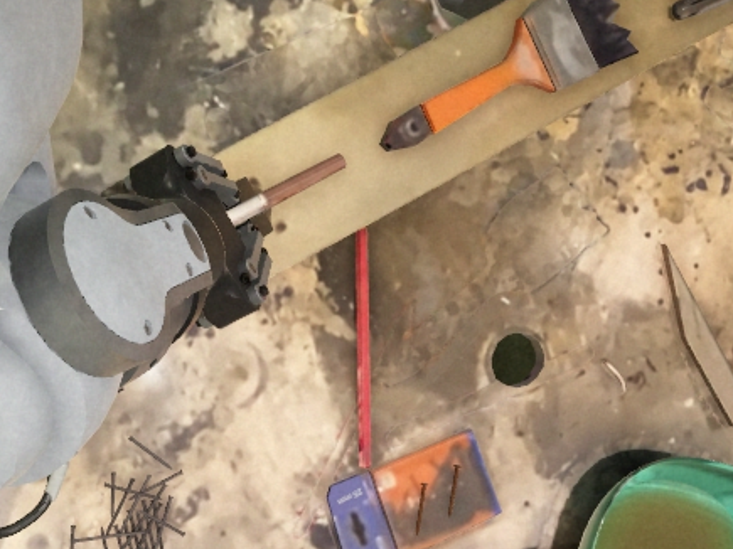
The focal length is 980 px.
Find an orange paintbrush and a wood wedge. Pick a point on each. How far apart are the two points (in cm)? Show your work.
Orange paintbrush: at (565, 44), depth: about 63.4 cm
Wood wedge: at (708, 364), depth: about 71.0 cm
Offset across the image: about 24.1 cm
Depth offset = 71.0 - 63.4 = 7.6 cm
Distance = sqrt(offset across the image^2 + depth offset^2) = sqrt(24.1^2 + 7.6^2) = 25.3 cm
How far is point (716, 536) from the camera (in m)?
0.704
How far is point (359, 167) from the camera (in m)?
0.629
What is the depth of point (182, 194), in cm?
47.2
